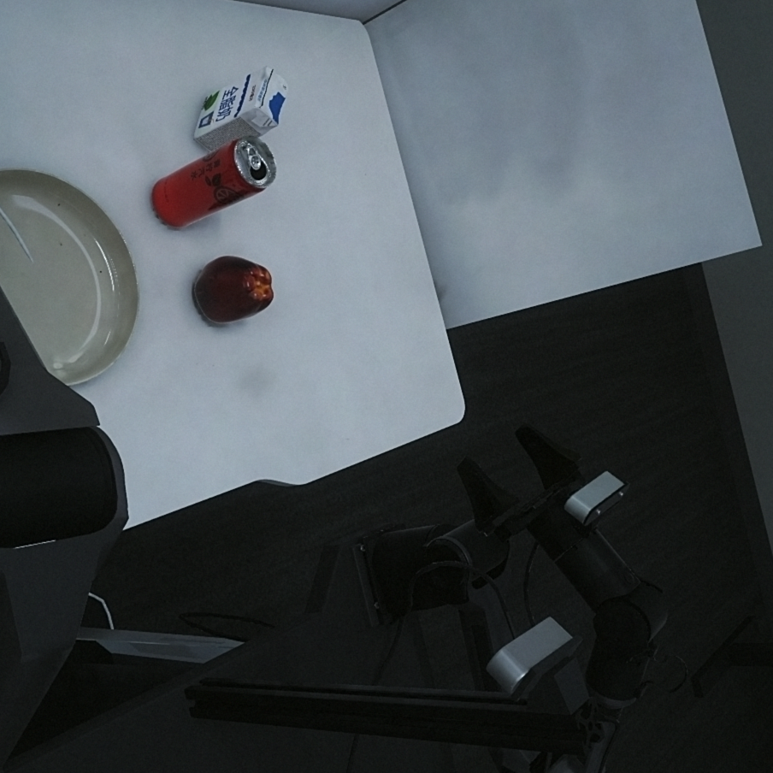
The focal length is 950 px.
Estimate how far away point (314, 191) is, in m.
1.227
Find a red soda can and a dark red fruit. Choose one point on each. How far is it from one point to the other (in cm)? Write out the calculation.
Red soda can: at (252, 158), depth ≈ 95.6 cm
Dark red fruit: at (233, 280), depth ≈ 101.2 cm
Difference in the image plane ≈ 12.0 cm
Depth difference = 101.2 - 95.6 = 5.6 cm
Distance = √(difference in the image plane² + depth difference²) = √(12.0² + 5.6²) = 13.2 cm
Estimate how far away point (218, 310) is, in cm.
102.9
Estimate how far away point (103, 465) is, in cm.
51.4
